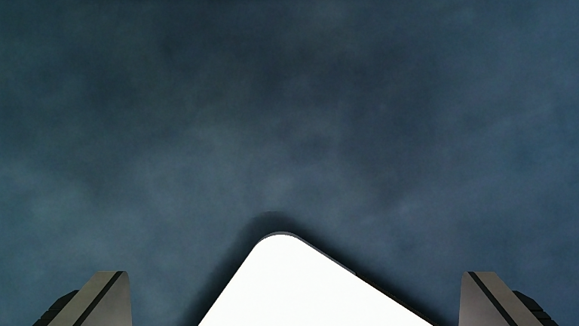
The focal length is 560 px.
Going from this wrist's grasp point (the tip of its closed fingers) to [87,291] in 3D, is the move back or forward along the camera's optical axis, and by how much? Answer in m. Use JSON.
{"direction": "back", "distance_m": 0.023}

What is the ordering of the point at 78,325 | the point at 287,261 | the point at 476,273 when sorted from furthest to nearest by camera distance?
the point at 287,261 → the point at 476,273 → the point at 78,325

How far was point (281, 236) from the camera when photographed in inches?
7.13

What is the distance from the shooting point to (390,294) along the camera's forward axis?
0.629 ft

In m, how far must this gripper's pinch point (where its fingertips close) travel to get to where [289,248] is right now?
0.030

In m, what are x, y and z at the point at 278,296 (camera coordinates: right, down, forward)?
(-0.004, 0.044, 0.183)

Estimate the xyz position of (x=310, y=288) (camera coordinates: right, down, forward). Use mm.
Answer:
(7, 41, 183)

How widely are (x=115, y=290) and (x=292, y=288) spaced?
66 mm

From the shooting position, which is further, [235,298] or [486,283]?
[235,298]

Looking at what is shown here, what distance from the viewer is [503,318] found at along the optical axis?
114mm

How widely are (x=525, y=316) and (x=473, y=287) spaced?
0.019m

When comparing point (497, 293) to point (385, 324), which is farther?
point (385, 324)

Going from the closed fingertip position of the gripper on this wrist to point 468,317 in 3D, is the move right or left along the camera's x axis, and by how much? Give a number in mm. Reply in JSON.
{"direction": "right", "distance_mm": 43}

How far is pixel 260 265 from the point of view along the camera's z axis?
181 mm

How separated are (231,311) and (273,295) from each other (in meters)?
0.015

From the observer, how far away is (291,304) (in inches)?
7.25

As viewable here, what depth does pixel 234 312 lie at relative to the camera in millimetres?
185

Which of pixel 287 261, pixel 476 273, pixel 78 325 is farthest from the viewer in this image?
pixel 287 261

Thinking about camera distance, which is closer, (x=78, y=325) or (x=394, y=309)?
(x=78, y=325)

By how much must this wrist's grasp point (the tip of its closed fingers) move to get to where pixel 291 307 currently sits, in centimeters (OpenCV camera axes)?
(-0.1, 1.2, 3.4)

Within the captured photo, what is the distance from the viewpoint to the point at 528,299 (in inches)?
5.18

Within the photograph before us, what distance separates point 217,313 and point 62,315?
0.250 ft

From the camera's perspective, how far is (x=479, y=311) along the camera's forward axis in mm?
129

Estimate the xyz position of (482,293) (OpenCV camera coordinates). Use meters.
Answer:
(0.044, 0.030, 0.127)

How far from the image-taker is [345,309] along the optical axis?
0.605 feet
